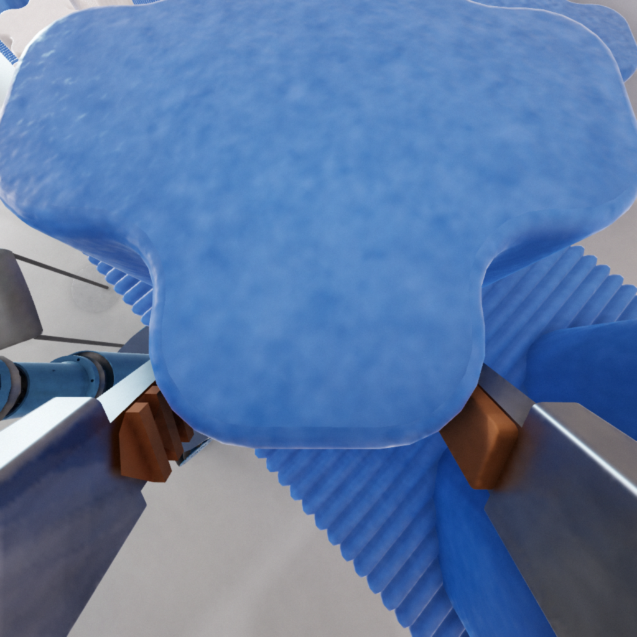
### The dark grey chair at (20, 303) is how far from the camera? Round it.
Somewhere near 81cm.

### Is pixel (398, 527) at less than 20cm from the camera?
yes

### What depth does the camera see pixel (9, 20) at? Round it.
Close to 35cm.

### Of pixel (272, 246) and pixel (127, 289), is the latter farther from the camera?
yes

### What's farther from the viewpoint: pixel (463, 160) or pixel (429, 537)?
Pixel (429, 537) sits farther back.

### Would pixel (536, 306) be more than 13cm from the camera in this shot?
no

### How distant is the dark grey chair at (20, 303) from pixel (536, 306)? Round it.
Roughly 134cm.

